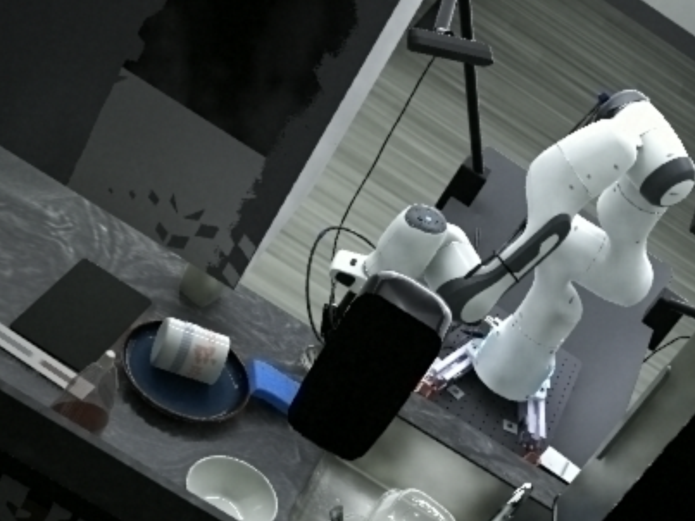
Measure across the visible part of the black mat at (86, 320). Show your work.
Physical size ≈ 14.1 cm
Edges: (52, 286), (112, 345)
Size in the image = √((112 − 52)² + (345 − 286)²) = 84 px
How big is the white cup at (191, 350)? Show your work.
Physical size ≈ 11.5 cm
Edges: (155, 339), (225, 362)
Size in the image = √((225 − 155)² + (362 − 339)²) = 74 px
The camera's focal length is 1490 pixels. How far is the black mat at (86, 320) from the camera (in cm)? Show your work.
Distance = focal length × physical size / size in the image = 1490 × 14.1 / 84 = 250.1 cm
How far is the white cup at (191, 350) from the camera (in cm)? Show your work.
Distance = focal length × physical size / size in the image = 1490 × 11.5 / 74 = 231.6 cm
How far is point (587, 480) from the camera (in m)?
2.077
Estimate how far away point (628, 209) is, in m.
2.650
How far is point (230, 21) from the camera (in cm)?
203.8
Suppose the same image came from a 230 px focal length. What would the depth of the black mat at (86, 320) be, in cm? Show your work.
Distance = focal length × physical size / size in the image = 230 × 14.1 / 84 = 38.6 cm
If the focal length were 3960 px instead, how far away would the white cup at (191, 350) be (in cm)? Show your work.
Distance = focal length × physical size / size in the image = 3960 × 11.5 / 74 = 615.4 cm
